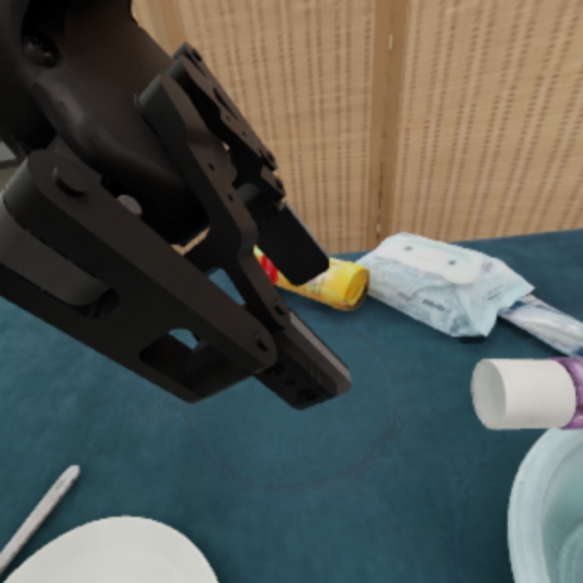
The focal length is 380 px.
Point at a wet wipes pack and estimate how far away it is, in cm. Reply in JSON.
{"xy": [464, 297], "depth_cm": 41.5}
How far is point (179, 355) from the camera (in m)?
0.091
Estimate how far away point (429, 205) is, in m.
1.007
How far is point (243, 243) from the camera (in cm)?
9.4
